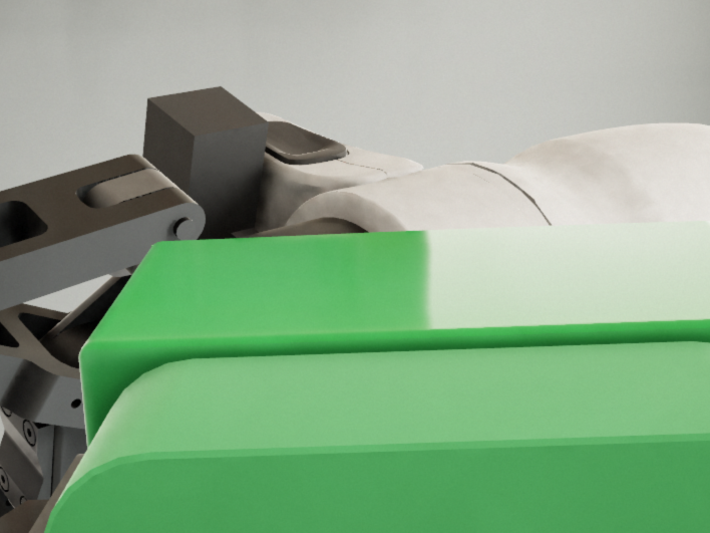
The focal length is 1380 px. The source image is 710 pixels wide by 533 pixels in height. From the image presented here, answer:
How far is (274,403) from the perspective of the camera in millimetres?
107

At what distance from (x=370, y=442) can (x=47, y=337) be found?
0.237 metres

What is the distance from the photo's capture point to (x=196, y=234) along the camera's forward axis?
31.1 centimetres

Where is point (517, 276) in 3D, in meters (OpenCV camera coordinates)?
(0.016, 0.001, 0.133)

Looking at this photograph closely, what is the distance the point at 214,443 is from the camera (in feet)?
0.327

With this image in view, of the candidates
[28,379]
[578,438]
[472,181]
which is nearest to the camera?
[578,438]

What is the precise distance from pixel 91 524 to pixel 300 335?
27mm

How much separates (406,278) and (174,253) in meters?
0.028

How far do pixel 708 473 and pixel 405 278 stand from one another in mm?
45

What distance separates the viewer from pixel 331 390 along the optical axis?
0.109 metres

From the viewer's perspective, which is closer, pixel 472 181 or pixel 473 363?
pixel 473 363

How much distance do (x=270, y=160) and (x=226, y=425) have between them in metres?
0.306

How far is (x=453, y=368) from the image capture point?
11.3cm

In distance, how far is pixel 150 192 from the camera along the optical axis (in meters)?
0.306

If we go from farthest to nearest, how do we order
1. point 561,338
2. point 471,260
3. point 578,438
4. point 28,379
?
1. point 28,379
2. point 471,260
3. point 561,338
4. point 578,438

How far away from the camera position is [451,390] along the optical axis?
0.354 ft

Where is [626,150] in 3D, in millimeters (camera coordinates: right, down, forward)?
(83, -36, 423)

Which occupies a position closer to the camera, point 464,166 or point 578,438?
point 578,438

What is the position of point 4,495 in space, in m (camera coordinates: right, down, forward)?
(-0.088, 0.057, 0.349)

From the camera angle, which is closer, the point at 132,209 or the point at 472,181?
the point at 132,209

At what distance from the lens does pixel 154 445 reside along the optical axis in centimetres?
10.0

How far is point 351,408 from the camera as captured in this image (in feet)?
0.346
